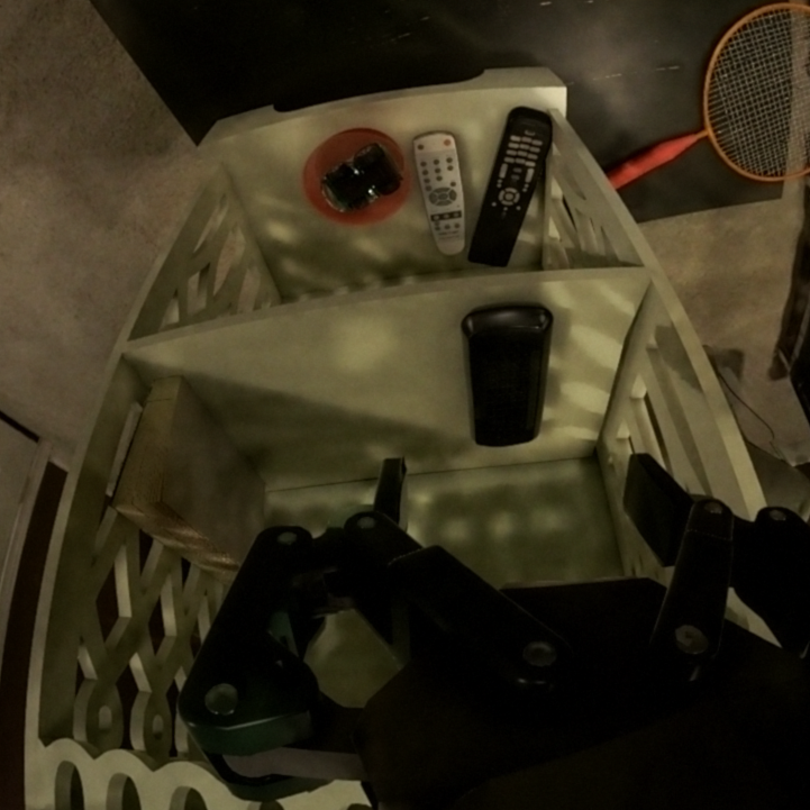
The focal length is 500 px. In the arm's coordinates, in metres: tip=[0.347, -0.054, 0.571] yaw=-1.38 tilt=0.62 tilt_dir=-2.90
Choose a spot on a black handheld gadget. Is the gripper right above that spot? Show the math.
Black handheld gadget: pixel (517, 362)
Going straight down, the gripper lands at: (435, 57)
Gap right in the image ≈ 0.035 m
Gap up in the image ≈ -0.097 m
Image right, in the arm's axes = (cos(yaw), sin(yaw)) = (cos(-1.38), sin(-1.38)) = (0.190, -0.982)
Image up, in the arm's axes = (-sin(yaw), cos(yaw)) = (0.982, 0.190)
Move = gap right × image right + gap up × image up = 0.035 × (0.190, -0.982) + (-0.097) × (0.982, 0.190) = (-0.089, -0.053) m
New position = tip + move = (0.347, -0.054) + (-0.089, -0.053) = (0.258, -0.107) m
Length of the move = √((-0.089)² + (-0.053)²) = 0.104 m
Lined up (within 0.02 m)? 0.104 ≥ 0.02, so no
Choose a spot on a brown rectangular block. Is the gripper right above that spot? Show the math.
Brown rectangular block: pixel (176, 438)
Going straight down, the gripper lands at: (435, 57)
Gap right in the image ≈ -0.203 m
Gap up in the image ≈ -0.120 m
Image right, in the arm's axes = (cos(yaw), sin(yaw)) = (cos(-1.38), sin(-1.38)) = (0.190, -0.982)
Image up, in the arm's axes = (-sin(yaw), cos(yaw)) = (0.982, 0.190)
Move = gap right × image right + gap up × image up = -0.203 × (0.190, -0.982) + (-0.120) × (0.982, 0.190) = (-0.156, 0.177) m
New position = tip + move = (0.347, -0.054) + (-0.156, 0.177) = (0.191, 0.123) m
Length of the move = √((-0.156)² + 0.177²) = 0.236 m
Lined up (within 0.02 m)? 0.236 ≥ 0.02, so no
